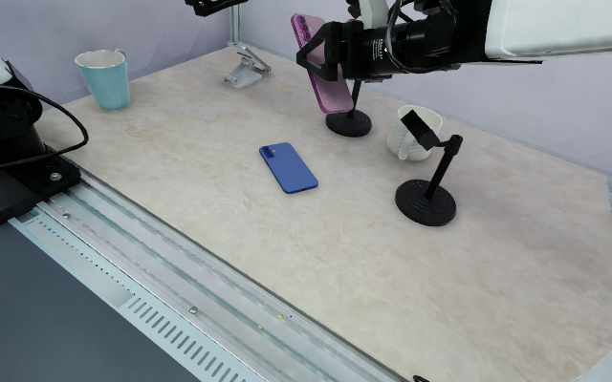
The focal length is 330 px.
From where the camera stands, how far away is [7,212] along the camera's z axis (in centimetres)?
49.4

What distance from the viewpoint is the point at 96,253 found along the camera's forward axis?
0.477m

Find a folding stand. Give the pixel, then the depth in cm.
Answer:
(246, 77), 92.9 cm

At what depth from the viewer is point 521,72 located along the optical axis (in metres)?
0.796

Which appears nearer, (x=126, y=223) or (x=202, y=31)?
(x=126, y=223)

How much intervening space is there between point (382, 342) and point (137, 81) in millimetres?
832

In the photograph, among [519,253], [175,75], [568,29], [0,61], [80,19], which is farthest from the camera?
[175,75]

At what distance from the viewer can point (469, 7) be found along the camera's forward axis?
284 mm

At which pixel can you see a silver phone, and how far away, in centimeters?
(248, 53), 85.6 centimeters

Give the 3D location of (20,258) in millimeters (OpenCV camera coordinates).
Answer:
(-392, 93, 459)

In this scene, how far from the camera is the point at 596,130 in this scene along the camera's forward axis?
0.781m

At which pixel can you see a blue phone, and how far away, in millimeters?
(276, 158), 673 millimeters

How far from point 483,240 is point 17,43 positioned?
96.6 centimetres

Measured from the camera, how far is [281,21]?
1.060m

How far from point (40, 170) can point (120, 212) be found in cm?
15.1

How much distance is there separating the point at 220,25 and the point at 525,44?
1056 mm

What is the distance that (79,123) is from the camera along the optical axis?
0.494 metres

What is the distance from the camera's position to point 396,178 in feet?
2.242

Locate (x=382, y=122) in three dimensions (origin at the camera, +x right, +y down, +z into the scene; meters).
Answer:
(0.192, -0.173, 0.845)

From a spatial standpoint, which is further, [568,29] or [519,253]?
[519,253]

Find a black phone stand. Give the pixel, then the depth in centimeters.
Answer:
(440,204), 60.8 centimeters
